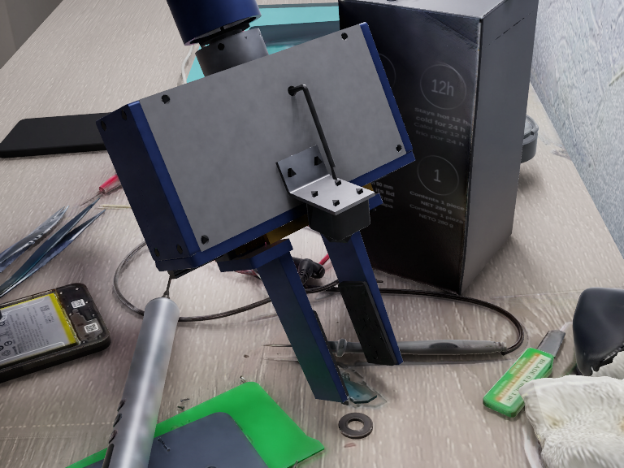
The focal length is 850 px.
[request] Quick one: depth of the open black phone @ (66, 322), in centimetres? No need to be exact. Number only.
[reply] 55
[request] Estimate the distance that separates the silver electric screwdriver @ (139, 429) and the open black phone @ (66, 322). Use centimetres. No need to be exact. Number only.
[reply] 13
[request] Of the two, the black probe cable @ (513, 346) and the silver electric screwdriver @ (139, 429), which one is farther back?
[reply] black probe cable
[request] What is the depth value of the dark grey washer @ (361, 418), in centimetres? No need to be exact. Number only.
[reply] 47
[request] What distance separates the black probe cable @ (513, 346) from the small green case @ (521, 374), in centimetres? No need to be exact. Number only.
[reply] 3
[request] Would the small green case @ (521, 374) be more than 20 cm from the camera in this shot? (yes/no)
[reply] yes
